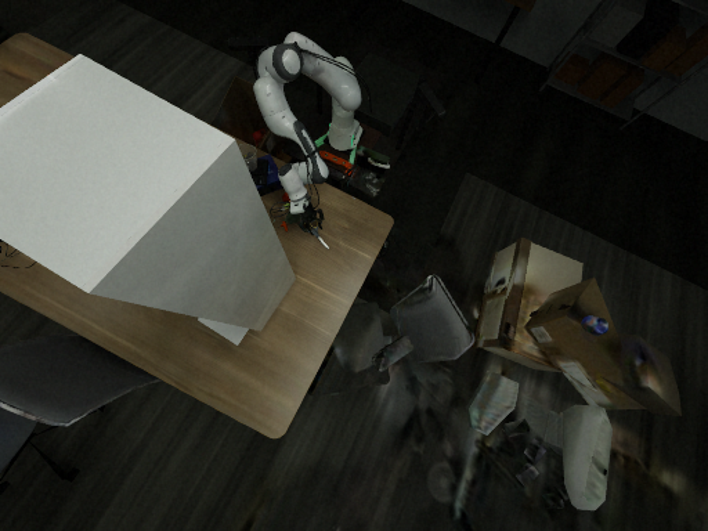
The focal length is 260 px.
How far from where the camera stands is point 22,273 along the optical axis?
115.3cm

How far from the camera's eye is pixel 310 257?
1.32 m

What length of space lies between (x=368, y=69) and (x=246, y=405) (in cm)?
197.9

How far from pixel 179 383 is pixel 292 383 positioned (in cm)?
47.5

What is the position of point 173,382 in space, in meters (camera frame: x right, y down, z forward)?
(-0.769, 0.498, 1.088)

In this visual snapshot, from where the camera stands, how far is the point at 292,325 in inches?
47.58

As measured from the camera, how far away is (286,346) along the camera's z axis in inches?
46.40

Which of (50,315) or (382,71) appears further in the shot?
(382,71)

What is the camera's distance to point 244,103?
2.05 meters

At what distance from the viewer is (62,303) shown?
1133 mm

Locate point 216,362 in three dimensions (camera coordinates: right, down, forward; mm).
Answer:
(-608, 431, 1127)

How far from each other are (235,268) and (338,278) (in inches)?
27.26

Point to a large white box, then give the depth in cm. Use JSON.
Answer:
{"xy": [185, 197], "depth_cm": 38.3}

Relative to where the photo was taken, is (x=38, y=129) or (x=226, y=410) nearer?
(x=38, y=129)

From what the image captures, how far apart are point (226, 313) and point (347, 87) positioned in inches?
39.74

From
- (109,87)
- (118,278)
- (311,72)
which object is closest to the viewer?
(118,278)

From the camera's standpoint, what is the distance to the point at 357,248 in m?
1.36

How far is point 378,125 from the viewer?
1.53 metres
